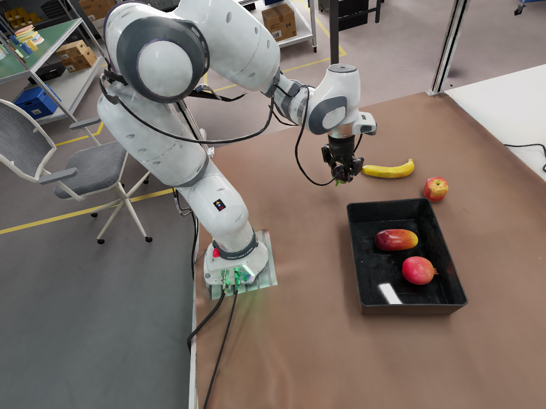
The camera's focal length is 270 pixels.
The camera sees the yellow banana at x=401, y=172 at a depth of 39 inches.
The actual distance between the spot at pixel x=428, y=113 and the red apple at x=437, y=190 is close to 20 inches.
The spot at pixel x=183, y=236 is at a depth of 79 inches.
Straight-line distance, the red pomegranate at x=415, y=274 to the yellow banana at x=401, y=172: 16 inches.
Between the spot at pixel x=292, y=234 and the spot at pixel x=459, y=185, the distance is 24 inches.
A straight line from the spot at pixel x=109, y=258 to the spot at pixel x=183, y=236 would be 23 inches long.
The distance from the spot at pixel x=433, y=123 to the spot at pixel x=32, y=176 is 91 inches.
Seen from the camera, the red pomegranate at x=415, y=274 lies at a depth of 28 inches.
